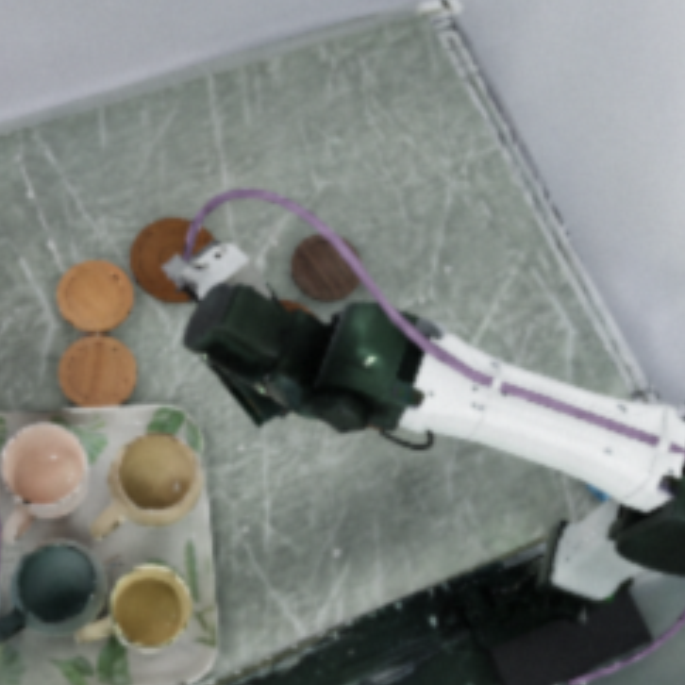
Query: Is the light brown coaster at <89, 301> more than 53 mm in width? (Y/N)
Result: Y
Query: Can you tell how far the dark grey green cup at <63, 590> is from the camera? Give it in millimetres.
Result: Its depth is about 973 mm.
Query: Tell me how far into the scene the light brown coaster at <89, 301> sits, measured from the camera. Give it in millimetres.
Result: 1080 mm from the camera.
